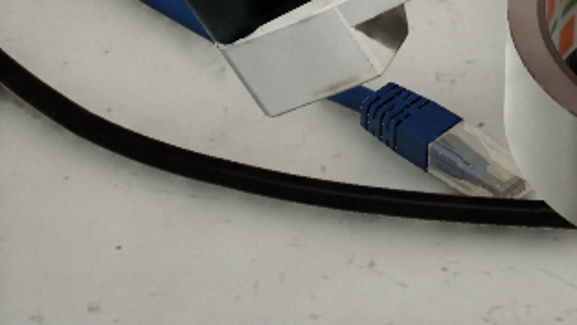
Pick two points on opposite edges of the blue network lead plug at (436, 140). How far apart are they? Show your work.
Physical size ≈ 4.4 cm
Edges: (365, 98), (525, 193)
Size in pixels = √((525 − 365)² + (193 − 98)²) = 186 px
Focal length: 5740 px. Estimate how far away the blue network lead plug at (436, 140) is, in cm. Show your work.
Distance = focal length × physical size ÷ size in pixels = 5740 × 4.4 ÷ 186 = 135.8 cm
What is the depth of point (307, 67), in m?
1.055
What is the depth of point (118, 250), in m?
1.267
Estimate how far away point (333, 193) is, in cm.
127.5
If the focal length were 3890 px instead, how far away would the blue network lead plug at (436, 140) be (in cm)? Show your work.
Distance = focal length × physical size ÷ size in pixels = 3890 × 4.4 ÷ 186 = 92.0 cm
